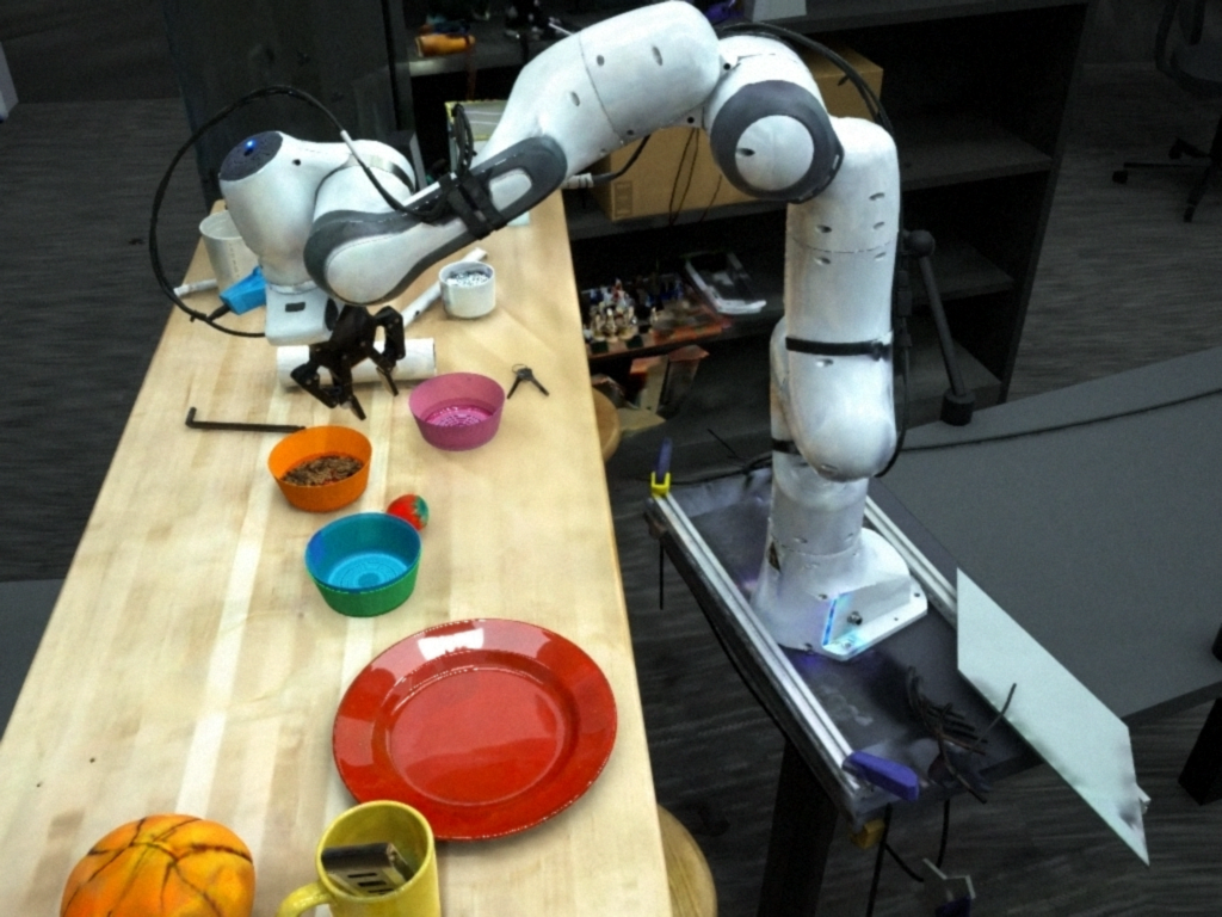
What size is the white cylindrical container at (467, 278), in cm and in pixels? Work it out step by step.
True size ≈ 7.8 cm
Edges: (440, 290), (495, 290)
Apparent size = 495 − 440 = 55 px
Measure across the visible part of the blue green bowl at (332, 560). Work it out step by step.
True size ≈ 11.9 cm
Edges: (305, 559), (421, 545)
Apparent size = √((421 − 305)² + (559 − 545)²) = 117 px
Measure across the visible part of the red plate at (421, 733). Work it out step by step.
True size ≈ 25.8 cm
Edges: (333, 730), (616, 730)
Apparent size = 616 − 333 = 283 px
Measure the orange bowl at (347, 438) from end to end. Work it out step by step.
True size ≈ 11.9 cm
Edges: (275, 480), (370, 456)
Apparent size = √((370 − 275)² + (480 − 456)²) = 98 px
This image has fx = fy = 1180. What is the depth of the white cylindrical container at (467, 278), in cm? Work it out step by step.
Distance = focal length × true size / apparent size = 1180 × 7.8 / 55 = 167.3 cm
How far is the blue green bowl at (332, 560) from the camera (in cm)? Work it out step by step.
Distance = focal length × true size / apparent size = 1180 × 11.9 / 117 = 120.0 cm
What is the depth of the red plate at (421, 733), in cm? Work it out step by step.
Distance = focal length × true size / apparent size = 1180 × 25.8 / 283 = 107.6 cm
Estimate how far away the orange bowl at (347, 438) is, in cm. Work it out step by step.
Distance = focal length × true size / apparent size = 1180 × 11.9 / 98 = 143.3 cm
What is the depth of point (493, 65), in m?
2.257
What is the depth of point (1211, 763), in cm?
212.6
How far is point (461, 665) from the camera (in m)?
1.159
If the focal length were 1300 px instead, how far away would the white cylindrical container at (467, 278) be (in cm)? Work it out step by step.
Distance = focal length × true size / apparent size = 1300 × 7.8 / 55 = 184.4 cm
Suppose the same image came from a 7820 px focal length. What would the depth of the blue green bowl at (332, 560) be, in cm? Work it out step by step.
Distance = focal length × true size / apparent size = 7820 × 11.9 / 117 = 795.4 cm
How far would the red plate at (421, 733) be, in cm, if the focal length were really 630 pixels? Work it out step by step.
Distance = focal length × true size / apparent size = 630 × 25.8 / 283 = 57.4 cm
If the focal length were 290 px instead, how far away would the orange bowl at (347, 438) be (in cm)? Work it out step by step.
Distance = focal length × true size / apparent size = 290 × 11.9 / 98 = 35.2 cm
